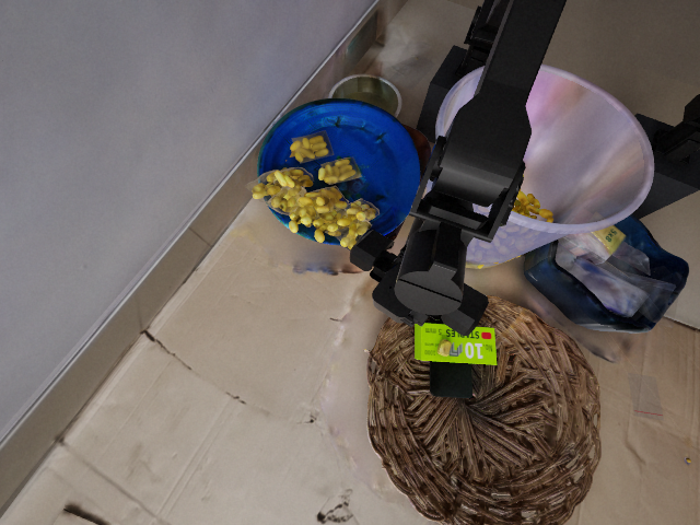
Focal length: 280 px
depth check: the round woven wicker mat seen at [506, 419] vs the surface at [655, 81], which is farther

The surface at [655, 81] is further.

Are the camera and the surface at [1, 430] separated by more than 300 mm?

Yes.

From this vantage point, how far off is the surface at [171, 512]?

470 mm.

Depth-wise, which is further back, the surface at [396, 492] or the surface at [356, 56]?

the surface at [356, 56]

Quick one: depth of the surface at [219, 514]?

It's 471 mm away.

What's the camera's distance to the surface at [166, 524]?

About 465 mm.

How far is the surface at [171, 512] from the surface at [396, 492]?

The distance is about 385 mm.

